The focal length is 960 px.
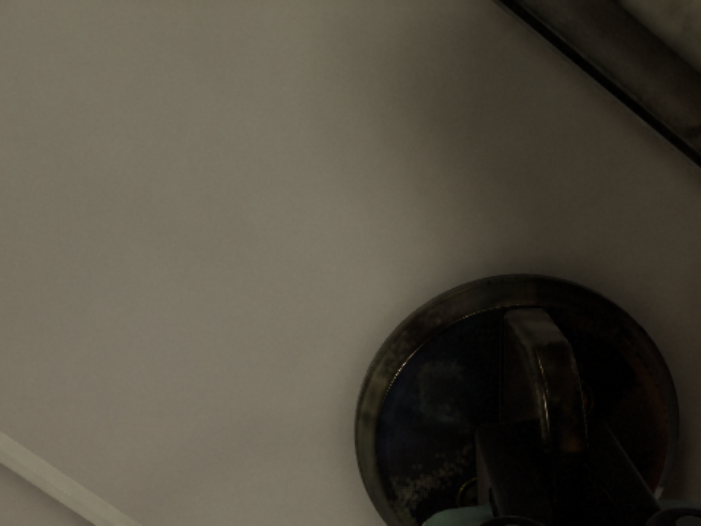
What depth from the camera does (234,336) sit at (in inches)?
7.18

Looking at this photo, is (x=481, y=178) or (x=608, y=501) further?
(x=481, y=178)

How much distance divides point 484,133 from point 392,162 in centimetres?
1.8

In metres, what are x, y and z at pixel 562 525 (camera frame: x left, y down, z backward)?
(-0.034, 0.042, -0.151)

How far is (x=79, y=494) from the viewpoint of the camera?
194 mm

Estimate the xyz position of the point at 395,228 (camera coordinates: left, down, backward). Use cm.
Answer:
(-0.8, -0.6, -17.8)

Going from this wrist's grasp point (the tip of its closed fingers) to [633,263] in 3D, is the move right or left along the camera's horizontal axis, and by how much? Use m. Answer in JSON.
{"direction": "right", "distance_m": 0.020}

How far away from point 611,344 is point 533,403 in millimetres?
27

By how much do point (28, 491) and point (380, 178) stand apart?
10.3cm

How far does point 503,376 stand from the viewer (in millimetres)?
171

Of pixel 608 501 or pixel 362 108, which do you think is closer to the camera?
pixel 608 501

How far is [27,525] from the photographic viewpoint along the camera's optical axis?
208 mm

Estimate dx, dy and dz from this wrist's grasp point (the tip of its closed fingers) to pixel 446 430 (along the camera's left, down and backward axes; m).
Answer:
(0.016, -0.007, -0.007)

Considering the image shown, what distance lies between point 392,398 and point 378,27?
0.067 m

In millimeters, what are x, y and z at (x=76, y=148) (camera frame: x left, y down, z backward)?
(50, -21, -174)

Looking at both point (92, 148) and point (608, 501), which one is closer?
point (608, 501)

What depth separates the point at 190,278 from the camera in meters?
0.180

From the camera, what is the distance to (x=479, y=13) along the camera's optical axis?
169mm

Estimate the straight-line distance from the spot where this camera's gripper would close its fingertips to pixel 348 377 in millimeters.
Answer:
40

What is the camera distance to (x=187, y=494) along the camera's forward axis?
0.623 feet

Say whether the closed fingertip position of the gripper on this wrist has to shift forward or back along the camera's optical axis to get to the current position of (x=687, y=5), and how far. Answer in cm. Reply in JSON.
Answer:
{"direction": "back", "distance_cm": 2.0}

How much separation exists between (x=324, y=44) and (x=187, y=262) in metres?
0.047

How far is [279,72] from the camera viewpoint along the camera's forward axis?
171mm

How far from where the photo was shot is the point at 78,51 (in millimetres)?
170

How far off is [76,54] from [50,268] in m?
0.040
